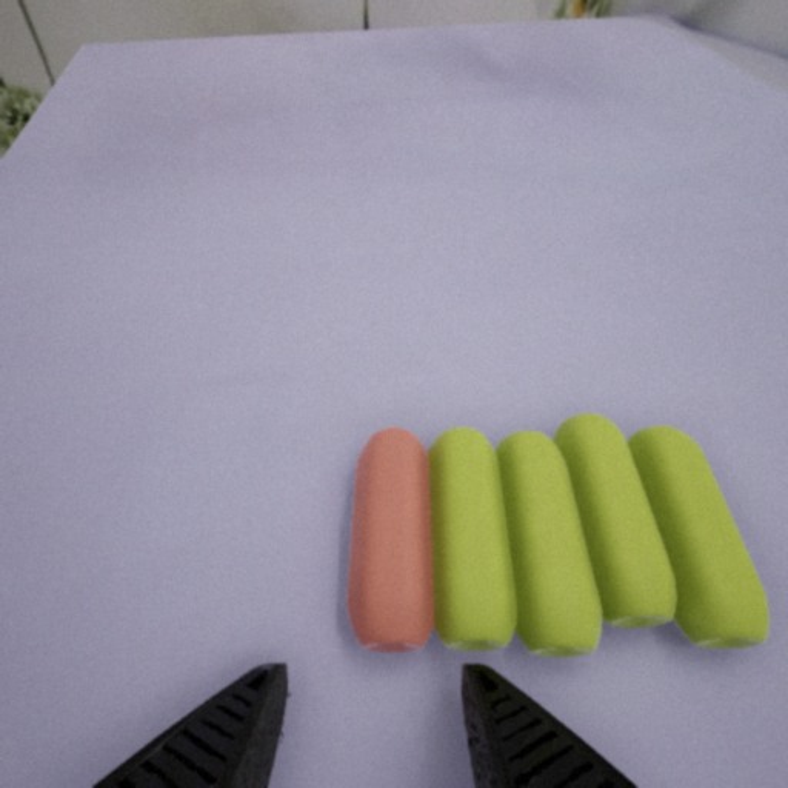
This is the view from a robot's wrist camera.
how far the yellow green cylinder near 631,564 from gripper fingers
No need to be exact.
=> 0.06 m
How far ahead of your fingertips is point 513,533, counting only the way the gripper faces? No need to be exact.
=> 0.02 m
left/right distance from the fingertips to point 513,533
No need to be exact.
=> 0.03 m right
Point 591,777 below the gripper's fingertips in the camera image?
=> yep
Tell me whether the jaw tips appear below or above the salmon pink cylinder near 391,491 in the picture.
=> below
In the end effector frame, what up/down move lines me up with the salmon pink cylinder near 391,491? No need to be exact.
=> 0.03 m up
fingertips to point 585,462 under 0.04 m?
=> nope
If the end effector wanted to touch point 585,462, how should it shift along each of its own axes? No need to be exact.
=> 0.05 m right, 0.03 m up, 0.03 m forward
